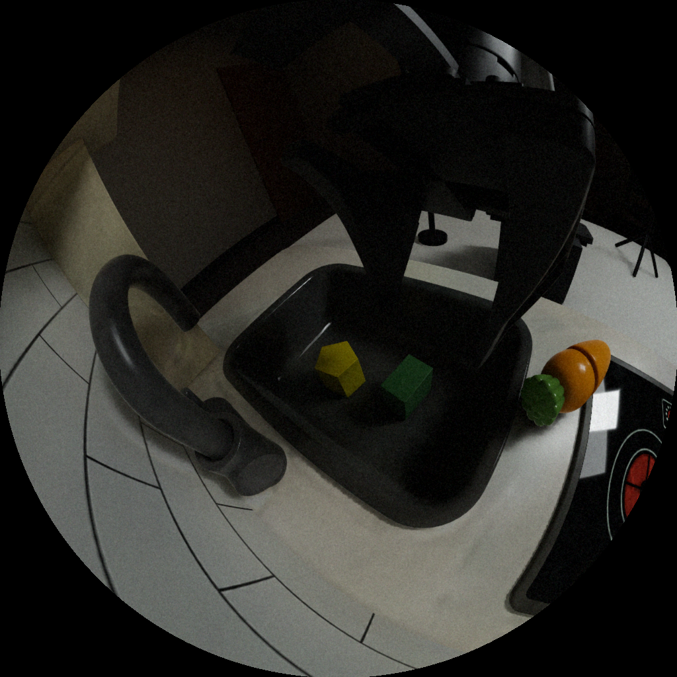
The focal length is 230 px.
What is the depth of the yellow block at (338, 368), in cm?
22.6
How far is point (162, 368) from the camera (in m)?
0.181
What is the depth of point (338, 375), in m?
0.198
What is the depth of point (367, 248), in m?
0.125
